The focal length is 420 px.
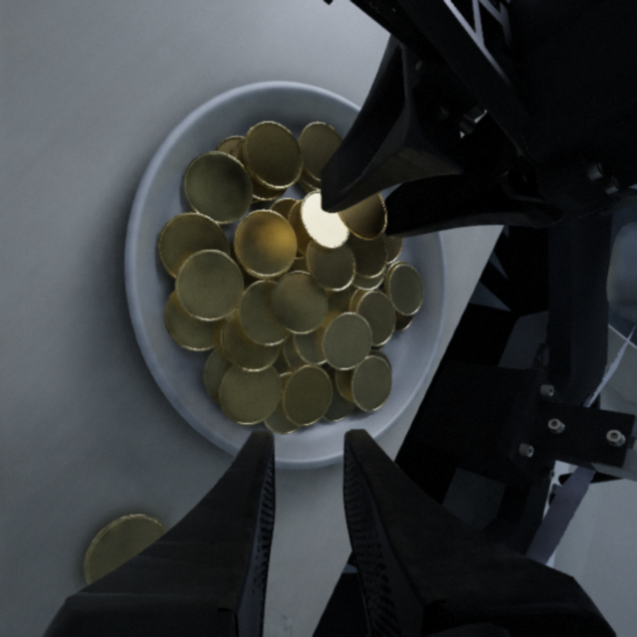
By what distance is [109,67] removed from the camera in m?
0.182

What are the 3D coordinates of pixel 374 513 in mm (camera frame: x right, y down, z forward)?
(11, 38, 83)

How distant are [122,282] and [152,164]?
5.2 centimetres

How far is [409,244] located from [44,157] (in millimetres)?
206

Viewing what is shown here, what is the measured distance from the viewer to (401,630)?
0.062 metres

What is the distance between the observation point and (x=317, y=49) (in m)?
0.245

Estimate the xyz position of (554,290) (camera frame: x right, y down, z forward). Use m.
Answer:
(0.216, -0.026, 0.387)

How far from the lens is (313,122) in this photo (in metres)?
0.232

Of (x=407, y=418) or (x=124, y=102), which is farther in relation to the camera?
(x=407, y=418)

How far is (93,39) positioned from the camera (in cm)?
17.9

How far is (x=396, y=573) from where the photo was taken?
6.5 cm

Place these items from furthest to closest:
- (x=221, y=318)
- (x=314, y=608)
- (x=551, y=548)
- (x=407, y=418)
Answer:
(x=551, y=548) → (x=407, y=418) → (x=314, y=608) → (x=221, y=318)

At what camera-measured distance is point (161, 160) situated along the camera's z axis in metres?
0.177

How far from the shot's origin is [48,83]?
16.9cm

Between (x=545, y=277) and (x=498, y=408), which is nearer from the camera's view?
(x=498, y=408)

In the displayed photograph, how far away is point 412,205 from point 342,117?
0.079 meters

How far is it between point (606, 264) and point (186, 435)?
1.393 ft
